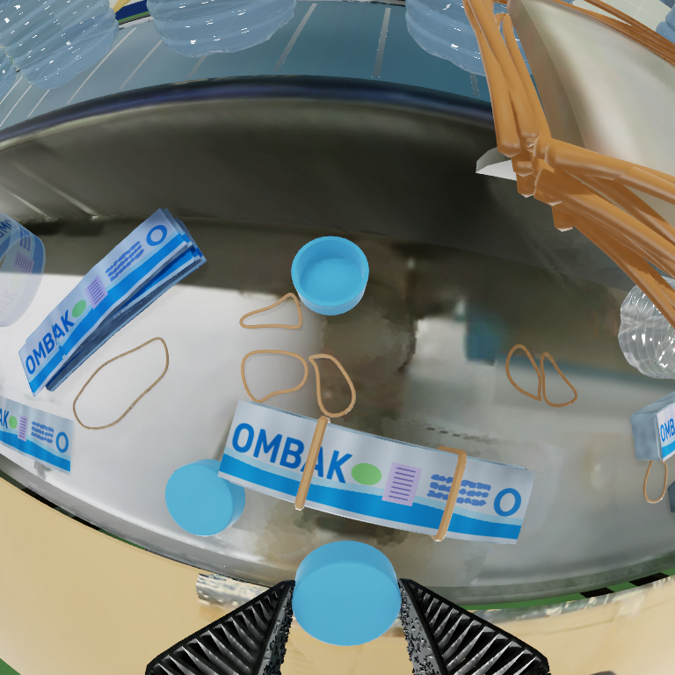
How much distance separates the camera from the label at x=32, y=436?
Roughly 14.6 centimetres from the viewpoint.

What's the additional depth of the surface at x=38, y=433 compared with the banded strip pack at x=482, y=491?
Looks like 3.7 centimetres.

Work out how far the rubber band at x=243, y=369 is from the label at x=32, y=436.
~14.5 centimetres

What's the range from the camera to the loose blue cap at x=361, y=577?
The depth is 8.2 centimetres.

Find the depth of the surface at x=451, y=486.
Somewhere near 11.0 centimetres.

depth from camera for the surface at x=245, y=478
That's 11.3 centimetres.

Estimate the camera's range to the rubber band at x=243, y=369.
15.3 centimetres from the camera.

